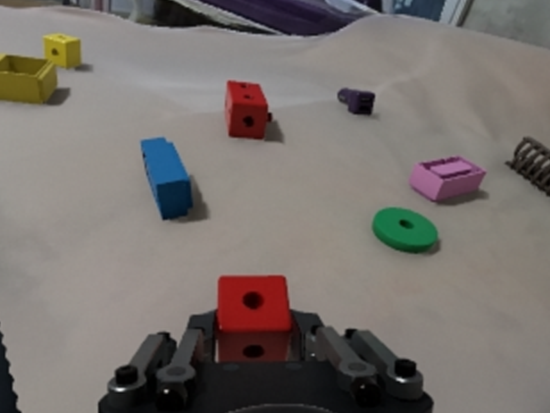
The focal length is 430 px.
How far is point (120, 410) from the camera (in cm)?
11.2
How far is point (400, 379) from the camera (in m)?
0.118
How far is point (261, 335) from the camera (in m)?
0.199
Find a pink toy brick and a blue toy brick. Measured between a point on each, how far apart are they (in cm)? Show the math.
Pink toy brick: pixel (454, 177), depth ≈ 36.7 cm
Blue toy brick: pixel (166, 193), depth ≈ 30.0 cm
Offset across the image ≈ 23.1 cm
Depth offset = 36.7 - 30.0 = 6.7 cm
Straight-line distance = √(offset across the image² + depth offset²) = √(23.1² + 6.7²) = 24.1 cm
